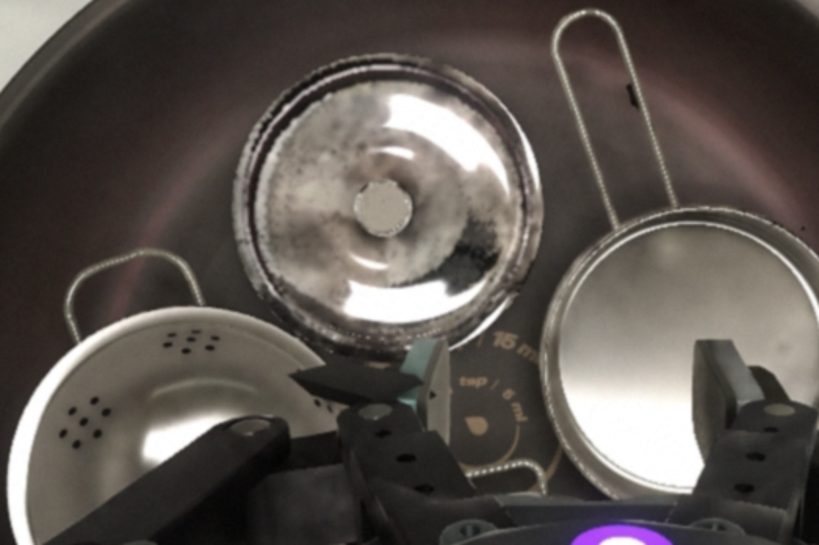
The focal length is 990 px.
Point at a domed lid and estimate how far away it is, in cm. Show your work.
Pixel: (351, 215)
Opposite edges: (232, 208), (542, 208)
Span in pixels = 542 − 232 = 310 px
Actual span ≈ 9.7 cm
Depth = focal length × actual span / span in pixels = 990 × 9.7 / 310 = 31.0 cm
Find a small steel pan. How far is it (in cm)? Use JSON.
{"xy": [619, 328], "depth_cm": 31.8}
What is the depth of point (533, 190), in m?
0.312
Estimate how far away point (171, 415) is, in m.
0.305
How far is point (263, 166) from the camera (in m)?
0.302
